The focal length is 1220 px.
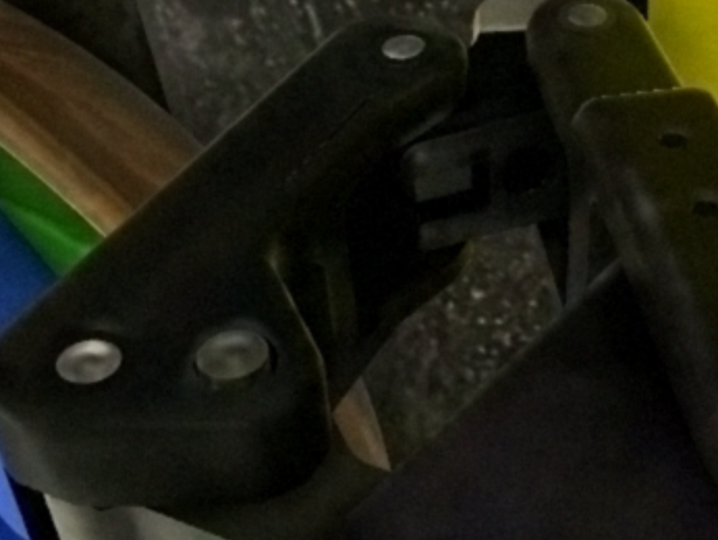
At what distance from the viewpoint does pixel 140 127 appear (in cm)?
26.2

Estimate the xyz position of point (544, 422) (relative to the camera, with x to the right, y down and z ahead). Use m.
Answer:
(0.013, 0.010, 0.082)

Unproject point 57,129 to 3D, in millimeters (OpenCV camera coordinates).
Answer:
(-52, -25, 220)

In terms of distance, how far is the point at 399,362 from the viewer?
0.346 metres

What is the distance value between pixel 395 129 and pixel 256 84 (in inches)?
7.93

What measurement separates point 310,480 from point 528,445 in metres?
0.017

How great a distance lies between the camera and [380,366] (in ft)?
1.149

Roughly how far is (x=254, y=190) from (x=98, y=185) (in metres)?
0.121

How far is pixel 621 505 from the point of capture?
0.248ft

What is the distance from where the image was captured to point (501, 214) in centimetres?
12.6

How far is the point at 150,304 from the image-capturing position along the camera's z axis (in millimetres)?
91

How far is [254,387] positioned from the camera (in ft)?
0.276

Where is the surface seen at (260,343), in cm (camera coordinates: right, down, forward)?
(-0.7, 0.5, 8.6)

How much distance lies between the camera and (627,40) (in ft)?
0.378

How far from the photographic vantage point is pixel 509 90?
0.121 m
